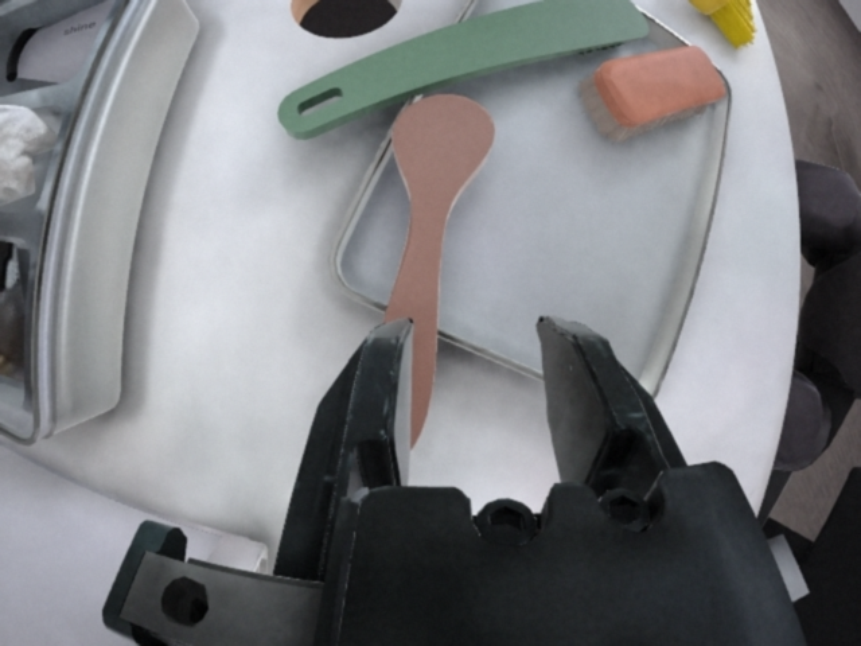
For the fingertips to be even with the green handled brush at (549, 35), the arm must advance 107 mm.
Measured left/right from the fingertips, the reddish-brown brush at (451, 156) sits 6 mm left.
The off-center distance of the green handled brush at (549, 35) from the gripper centerline is 40 mm right.
